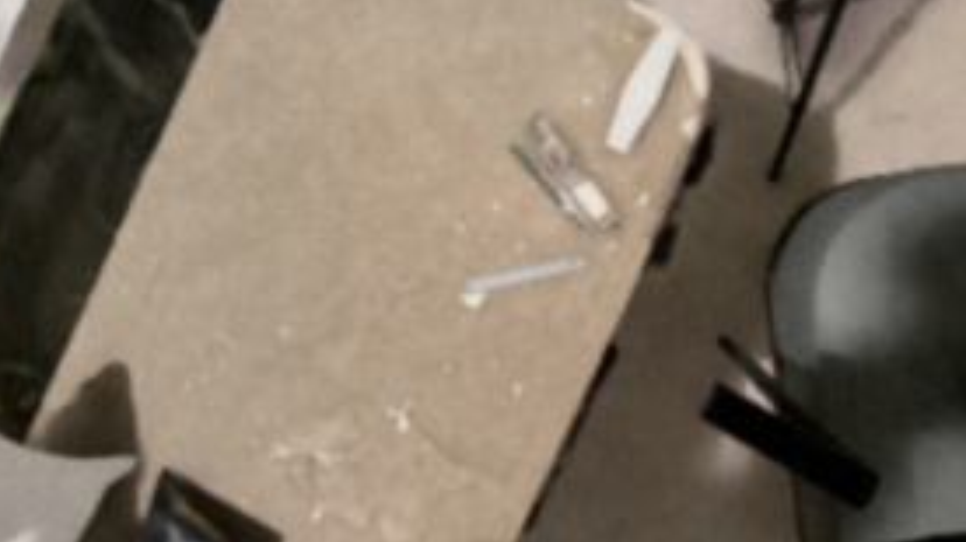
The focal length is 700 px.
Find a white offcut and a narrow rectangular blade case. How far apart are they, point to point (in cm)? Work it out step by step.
White offcut: at (635, 103), depth ≈ 48.2 cm
Narrow rectangular blade case: at (537, 131), depth ≈ 49.3 cm
Offset in the image plane ≈ 6.9 cm
Depth offset = 49.3 - 48.2 = 1.1 cm
Straight-line distance = √(offset in the image plane² + depth offset²) = √(6.9² + 1.1²) = 7.0 cm
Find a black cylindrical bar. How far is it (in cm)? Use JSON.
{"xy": [817, 456], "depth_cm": 41.2}
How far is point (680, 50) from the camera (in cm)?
48.8
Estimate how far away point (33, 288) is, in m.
1.194
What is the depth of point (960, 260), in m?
0.723
